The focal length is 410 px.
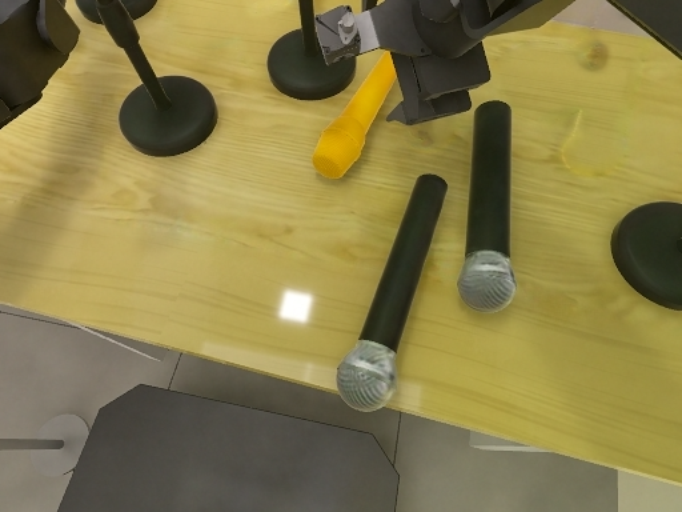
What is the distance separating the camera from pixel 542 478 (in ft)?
3.185

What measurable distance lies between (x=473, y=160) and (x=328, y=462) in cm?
62.3

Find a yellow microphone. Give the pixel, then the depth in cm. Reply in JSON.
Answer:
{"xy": [357, 114], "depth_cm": 43.4}

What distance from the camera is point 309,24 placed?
17.83 inches

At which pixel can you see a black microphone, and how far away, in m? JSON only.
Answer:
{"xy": [368, 358], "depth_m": 0.319}

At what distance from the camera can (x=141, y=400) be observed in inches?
32.59

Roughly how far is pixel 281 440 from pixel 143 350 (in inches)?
17.15

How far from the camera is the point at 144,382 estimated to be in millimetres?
1080

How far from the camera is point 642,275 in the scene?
1.222 feet

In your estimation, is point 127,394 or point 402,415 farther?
point 402,415

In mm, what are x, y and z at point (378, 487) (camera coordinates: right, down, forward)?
(70, 425, 757)

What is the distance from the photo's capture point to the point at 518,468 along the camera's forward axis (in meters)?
0.980

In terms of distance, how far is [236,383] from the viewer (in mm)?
1074

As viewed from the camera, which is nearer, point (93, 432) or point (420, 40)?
point (420, 40)

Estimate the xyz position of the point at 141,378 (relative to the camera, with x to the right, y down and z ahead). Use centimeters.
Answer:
(-52.5, 32.1, 108.5)

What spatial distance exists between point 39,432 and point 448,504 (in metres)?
1.010

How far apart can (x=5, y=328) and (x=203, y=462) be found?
0.790 meters

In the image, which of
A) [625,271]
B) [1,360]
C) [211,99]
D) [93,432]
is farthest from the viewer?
[1,360]

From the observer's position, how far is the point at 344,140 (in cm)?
41.3
